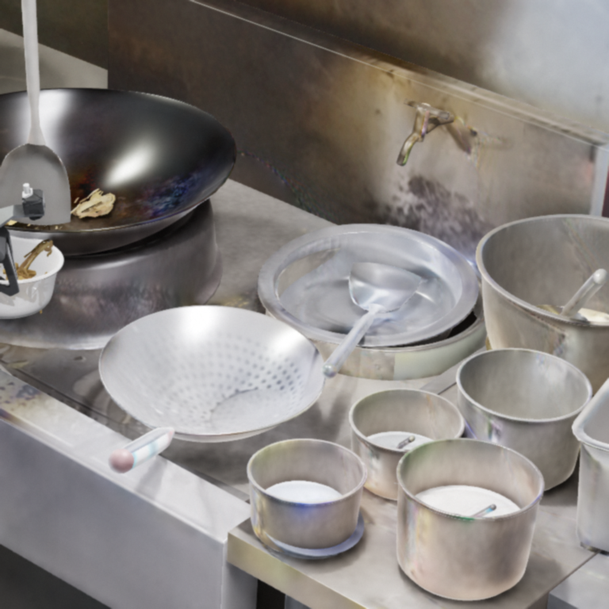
The z-distance from the camera to the steel container near (x=434, y=480) is 2.30 meters.
Comparing the perforated steel strainer near (x=155, y=374) with the small metal container near (x=285, y=510), the nearer to the camera is the small metal container.
The camera's distance to pixel (x=78, y=103) comes out to 3.01 meters.
The perforated steel strainer near (x=155, y=374) and the steel container near (x=434, y=480) are 0.46 meters apart.
